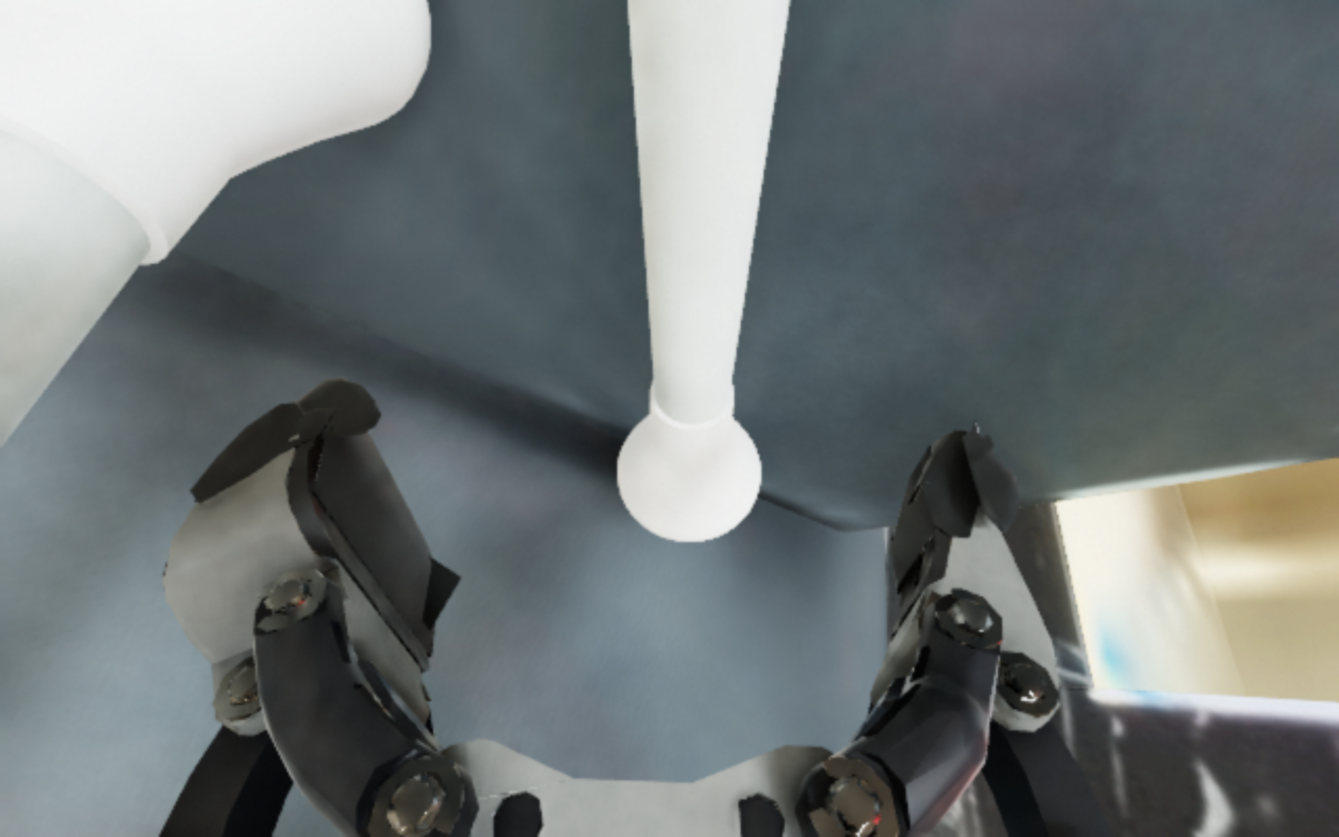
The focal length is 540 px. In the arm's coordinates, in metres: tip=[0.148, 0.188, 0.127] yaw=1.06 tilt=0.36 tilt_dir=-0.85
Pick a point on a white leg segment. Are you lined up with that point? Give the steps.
White leg segment: at (708, 469)
Going straight down, the gripper lands at: (674, 323)
Offset right in the image ≈ 0.013 m
Offset up in the image ≈ -0.081 m
Image right, in the arm's axes = (cos(yaw), sin(yaw)) = (cos(1.06), sin(1.06)) = (0.489, 0.872)
Image up, in the arm's axes = (-sin(yaw), cos(yaw)) = (-0.872, 0.489)
Move = offset right × image right + offset up × image up = 0.013 × (0.489, 0.872) + (-0.081) × (-0.872, 0.489) = (0.077, -0.028) m
Goal = tip + move = (0.148, 0.188) + (0.077, -0.028) = (0.225, 0.160) m
Length of the move = √(0.077² + (-0.028)²) = 0.082 m
Lined up (within 0.02 m)? 0.082 ≥ 0.02, so no
